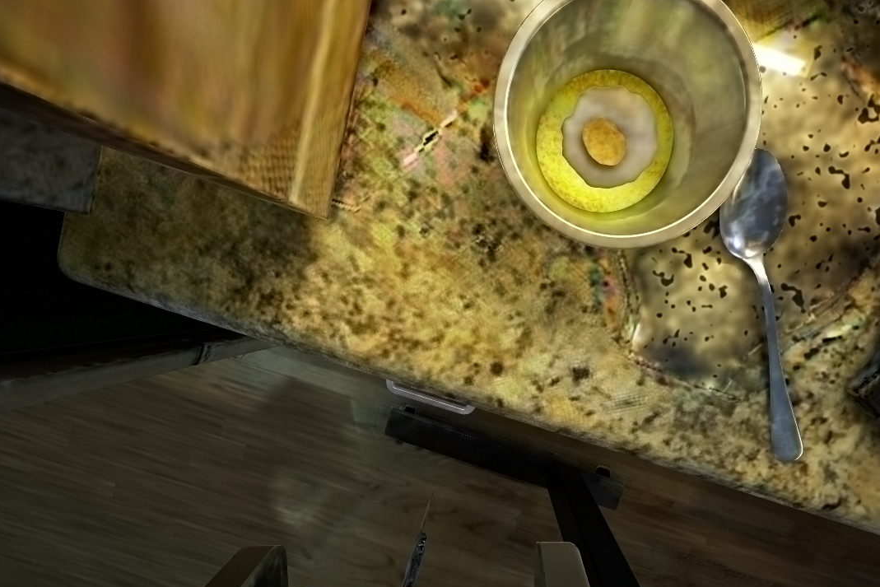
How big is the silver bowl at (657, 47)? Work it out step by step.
Actual size: about 14.0 cm
Opposite edges: (526, 207), (727, 6)
Apparent size = sqrt((727 - 526)^2 + (207 - 6)^2) = 284 px
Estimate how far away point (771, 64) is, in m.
0.27
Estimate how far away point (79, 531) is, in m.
1.29
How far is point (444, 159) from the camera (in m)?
0.28
